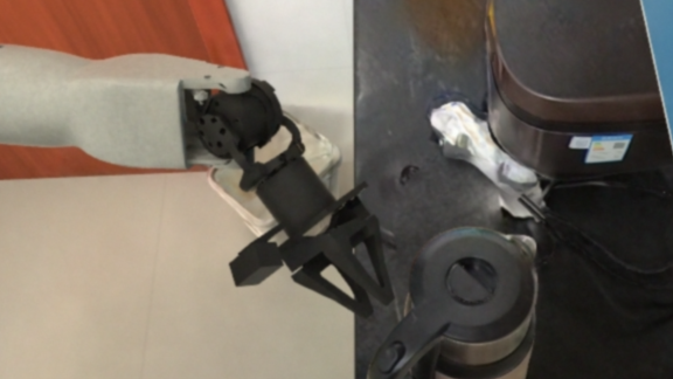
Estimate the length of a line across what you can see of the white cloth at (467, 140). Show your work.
Real size ≈ 17.9 cm
Endpoints: (432, 112), (531, 191)
Size in pixels = √((531 − 432)² + (191 − 112)²) = 127 px
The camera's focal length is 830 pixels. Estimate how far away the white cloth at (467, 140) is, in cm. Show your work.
Distance = focal length × real size / size in pixels = 830 × 17.9 / 127 = 117.0 cm
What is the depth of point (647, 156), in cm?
105.2
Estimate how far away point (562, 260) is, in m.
1.094
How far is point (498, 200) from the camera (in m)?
1.152
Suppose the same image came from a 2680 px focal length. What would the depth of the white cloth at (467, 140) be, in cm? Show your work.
Distance = focal length × real size / size in pixels = 2680 × 17.9 / 127 = 377.7 cm
